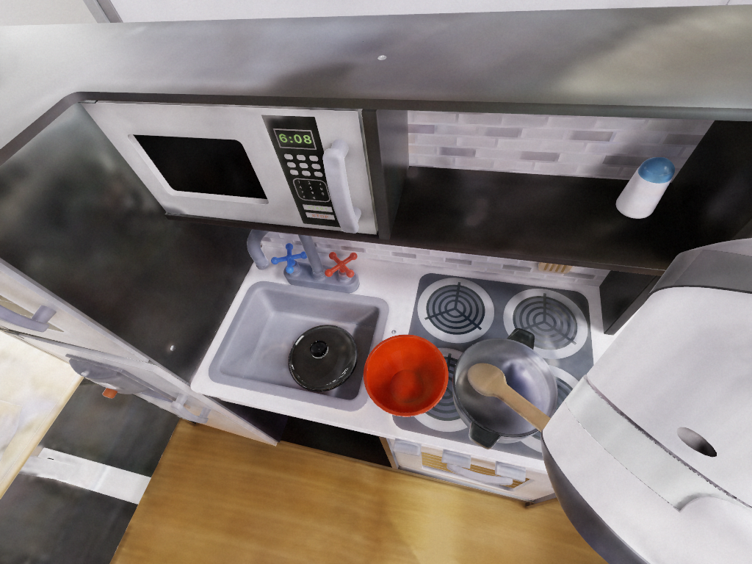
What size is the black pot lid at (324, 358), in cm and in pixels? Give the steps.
Actual size ≈ 11.6 cm
Edges: (288, 358), (357, 358)
Apparent size = 357 - 288 = 69 px
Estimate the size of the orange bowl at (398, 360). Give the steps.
Actual size ≈ 10.8 cm
Edges: (368, 394), (443, 356)
Apparent size = √((443 - 368)² + (394 - 356)²) = 84 px
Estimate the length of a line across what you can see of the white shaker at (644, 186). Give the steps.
Actual size ≈ 3.2 cm
Edges: (631, 178), (661, 196)
Apparent size = √((661 - 631)² + (196 - 178)²) = 35 px
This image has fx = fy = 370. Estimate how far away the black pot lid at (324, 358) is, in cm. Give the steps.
Distance = focal length × actual size / apparent size = 370 × 11.6 / 69 = 62.2 cm
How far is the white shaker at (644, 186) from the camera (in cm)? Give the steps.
Distance = focal length × actual size / apparent size = 370 × 3.2 / 35 = 33.8 cm
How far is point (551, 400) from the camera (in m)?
0.445
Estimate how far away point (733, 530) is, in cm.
15.5
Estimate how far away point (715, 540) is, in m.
0.158
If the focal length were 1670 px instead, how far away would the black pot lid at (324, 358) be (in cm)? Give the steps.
Distance = focal length × actual size / apparent size = 1670 × 11.6 / 69 = 280.8 cm
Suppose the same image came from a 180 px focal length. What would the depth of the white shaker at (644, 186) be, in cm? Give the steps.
Distance = focal length × actual size / apparent size = 180 × 3.2 / 35 = 16.5 cm
